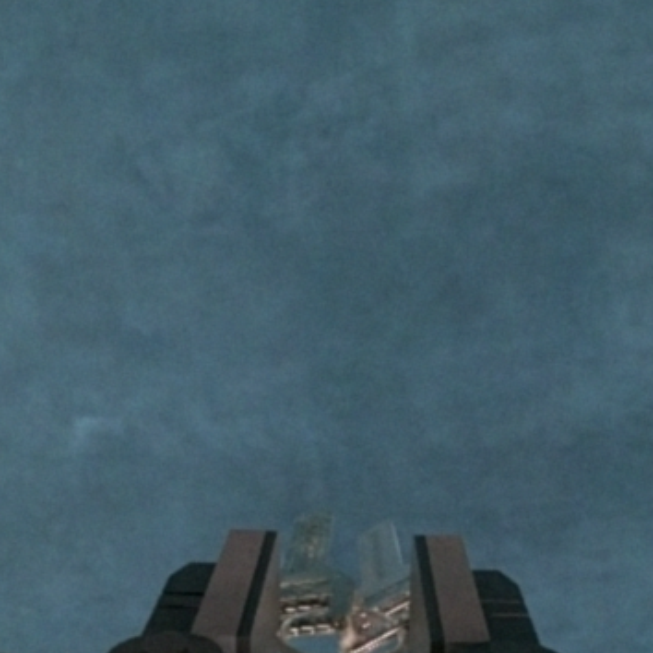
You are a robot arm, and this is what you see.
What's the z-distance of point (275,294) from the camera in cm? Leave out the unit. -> 25
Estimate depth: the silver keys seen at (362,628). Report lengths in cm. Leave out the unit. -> 16
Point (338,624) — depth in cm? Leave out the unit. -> 16
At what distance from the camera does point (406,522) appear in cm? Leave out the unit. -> 26
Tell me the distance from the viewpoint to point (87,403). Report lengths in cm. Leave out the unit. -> 26
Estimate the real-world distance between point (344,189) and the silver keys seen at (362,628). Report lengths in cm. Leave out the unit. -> 11
